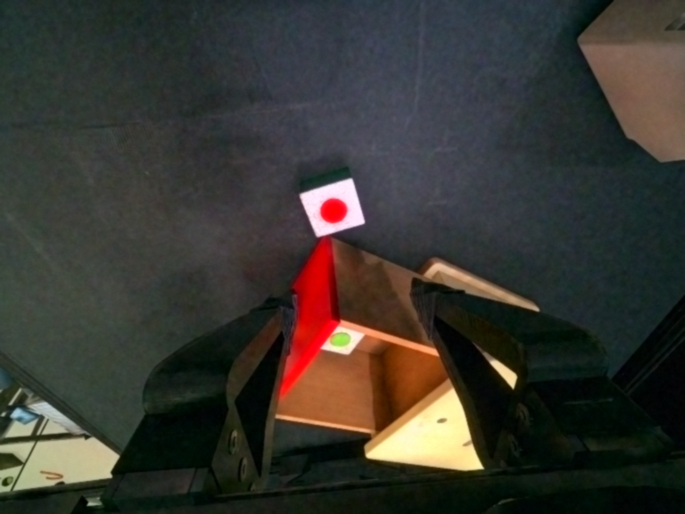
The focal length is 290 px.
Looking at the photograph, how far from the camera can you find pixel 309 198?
19.8 cm

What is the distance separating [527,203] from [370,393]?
0.216m

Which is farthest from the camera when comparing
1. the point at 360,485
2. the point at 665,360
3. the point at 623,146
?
the point at 665,360

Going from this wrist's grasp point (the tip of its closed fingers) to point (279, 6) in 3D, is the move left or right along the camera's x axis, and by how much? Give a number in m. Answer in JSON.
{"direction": "left", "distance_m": 0.039}

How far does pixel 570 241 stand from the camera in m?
0.272

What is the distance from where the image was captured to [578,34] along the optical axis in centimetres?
17.6

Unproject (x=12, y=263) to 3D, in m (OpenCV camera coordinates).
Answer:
(-0.259, 0.005, 0.231)

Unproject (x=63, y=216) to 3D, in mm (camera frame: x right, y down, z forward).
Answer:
(-201, -29, 212)

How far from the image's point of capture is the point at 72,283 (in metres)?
0.247

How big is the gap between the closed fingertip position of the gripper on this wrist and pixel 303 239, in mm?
107

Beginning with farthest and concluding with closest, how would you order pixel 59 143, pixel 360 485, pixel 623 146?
pixel 623 146, pixel 59 143, pixel 360 485

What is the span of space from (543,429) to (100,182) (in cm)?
26.5

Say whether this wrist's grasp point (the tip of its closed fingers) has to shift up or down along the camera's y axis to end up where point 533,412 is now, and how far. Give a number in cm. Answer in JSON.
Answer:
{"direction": "down", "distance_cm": 1.9}

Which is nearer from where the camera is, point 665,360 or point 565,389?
point 565,389

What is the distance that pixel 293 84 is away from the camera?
6.97 inches

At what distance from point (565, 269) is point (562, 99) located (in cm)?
17.0

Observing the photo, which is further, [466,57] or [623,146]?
[623,146]

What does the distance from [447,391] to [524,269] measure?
0.523ft

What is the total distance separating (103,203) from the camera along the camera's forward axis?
0.686 feet

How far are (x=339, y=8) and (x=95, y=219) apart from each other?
0.216 m

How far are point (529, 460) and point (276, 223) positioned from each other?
202 mm

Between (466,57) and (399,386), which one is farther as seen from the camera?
(399,386)

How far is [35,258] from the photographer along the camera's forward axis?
0.230m

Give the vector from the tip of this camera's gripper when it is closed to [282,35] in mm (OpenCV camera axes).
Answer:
(-39, -139, 16)

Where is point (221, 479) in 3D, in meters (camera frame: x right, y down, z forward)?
(-0.026, 0.048, 0.063)

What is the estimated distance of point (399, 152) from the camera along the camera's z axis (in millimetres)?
207

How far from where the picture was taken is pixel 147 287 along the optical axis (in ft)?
0.845
